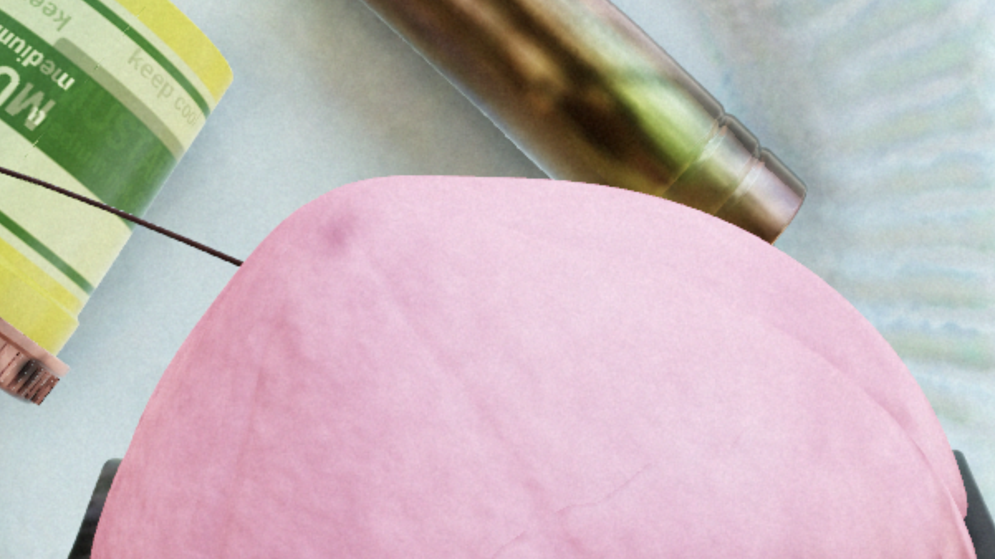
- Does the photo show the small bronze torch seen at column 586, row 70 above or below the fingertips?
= above
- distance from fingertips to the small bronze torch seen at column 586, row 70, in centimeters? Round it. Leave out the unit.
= 10
